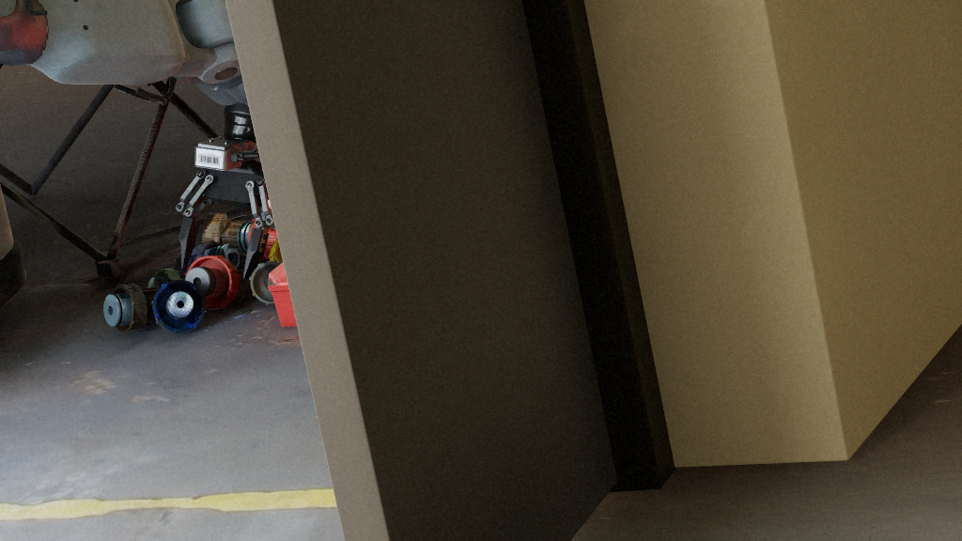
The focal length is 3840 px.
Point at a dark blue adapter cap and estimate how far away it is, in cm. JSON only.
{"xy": [183, 307], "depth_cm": 426.8}
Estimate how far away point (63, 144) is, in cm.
496.9
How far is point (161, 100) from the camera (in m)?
4.073
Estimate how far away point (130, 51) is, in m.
3.988
